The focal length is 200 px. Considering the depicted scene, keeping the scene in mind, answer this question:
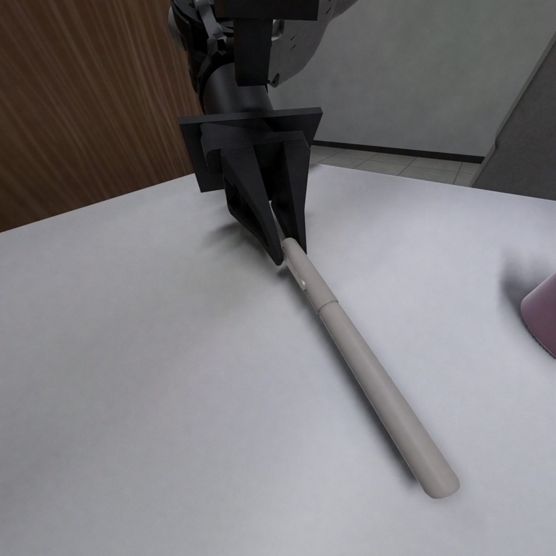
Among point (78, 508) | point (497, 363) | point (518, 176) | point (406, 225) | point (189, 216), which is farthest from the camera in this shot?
point (518, 176)

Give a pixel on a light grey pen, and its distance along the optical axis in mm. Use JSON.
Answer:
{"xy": [393, 403], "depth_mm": 77}

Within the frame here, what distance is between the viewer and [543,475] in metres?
0.078

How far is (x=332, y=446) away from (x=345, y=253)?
0.145 metres

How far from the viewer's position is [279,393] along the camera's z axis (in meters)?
0.102

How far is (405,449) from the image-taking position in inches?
2.79

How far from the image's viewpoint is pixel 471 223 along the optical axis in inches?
8.58

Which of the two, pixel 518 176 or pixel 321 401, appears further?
pixel 518 176

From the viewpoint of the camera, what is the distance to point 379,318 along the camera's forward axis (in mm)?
133

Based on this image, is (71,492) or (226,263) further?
(226,263)

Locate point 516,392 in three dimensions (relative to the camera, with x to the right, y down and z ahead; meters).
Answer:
(0.121, 0.058, 0.099)

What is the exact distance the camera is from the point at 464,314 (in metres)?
0.133

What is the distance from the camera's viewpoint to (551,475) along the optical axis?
7.8cm

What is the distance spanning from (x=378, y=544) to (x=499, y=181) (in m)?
0.739

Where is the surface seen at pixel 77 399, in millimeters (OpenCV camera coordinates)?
(-105, 64, 103)

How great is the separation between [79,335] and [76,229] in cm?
18.2

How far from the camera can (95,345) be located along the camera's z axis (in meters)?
0.125

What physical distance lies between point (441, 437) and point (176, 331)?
0.151 metres
